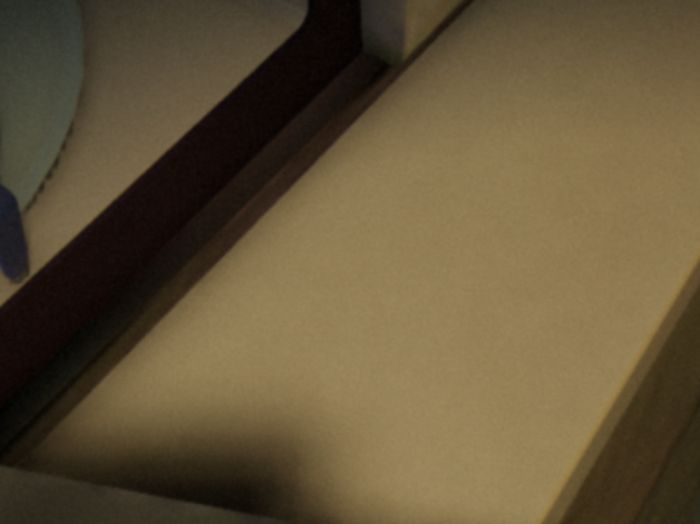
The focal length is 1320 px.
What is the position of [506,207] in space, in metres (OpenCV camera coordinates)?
(0.066, -0.023, 0.557)

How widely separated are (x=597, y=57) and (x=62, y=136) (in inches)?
10.08

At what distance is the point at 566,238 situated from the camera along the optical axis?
54.5 cm

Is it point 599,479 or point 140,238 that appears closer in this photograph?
point 140,238

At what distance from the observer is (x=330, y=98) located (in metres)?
0.57

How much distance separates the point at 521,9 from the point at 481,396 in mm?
221

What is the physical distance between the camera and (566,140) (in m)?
0.58

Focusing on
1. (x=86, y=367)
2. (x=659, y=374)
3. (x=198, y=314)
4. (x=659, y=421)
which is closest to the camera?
(x=86, y=367)

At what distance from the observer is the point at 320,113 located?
56.6 centimetres

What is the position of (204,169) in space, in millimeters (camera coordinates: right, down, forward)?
(-58, -37, 523)

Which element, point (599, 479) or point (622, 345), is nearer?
point (622, 345)

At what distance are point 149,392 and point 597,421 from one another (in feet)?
0.56

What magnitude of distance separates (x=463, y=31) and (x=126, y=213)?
8.41 inches

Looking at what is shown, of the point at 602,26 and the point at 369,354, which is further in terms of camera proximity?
the point at 602,26

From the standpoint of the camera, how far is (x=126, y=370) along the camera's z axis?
51.3 cm

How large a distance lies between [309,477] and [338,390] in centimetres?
3.8

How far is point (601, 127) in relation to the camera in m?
0.58

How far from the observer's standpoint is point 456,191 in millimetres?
564

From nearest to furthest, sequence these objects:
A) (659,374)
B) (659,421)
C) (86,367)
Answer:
(86,367) → (659,374) → (659,421)

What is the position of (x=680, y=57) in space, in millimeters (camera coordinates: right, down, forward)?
(153, -95, 609)

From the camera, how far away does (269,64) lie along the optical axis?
1.735ft

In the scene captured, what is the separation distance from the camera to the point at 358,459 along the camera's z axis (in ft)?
1.59

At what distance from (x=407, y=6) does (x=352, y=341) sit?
0.14 meters
